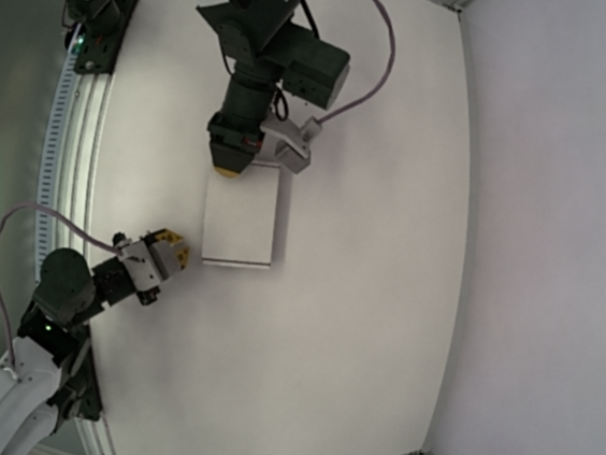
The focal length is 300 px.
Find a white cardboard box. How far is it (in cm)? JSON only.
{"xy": [244, 227], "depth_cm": 42.4}
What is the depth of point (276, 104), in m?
0.33
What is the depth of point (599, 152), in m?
0.31
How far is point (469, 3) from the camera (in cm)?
57.9
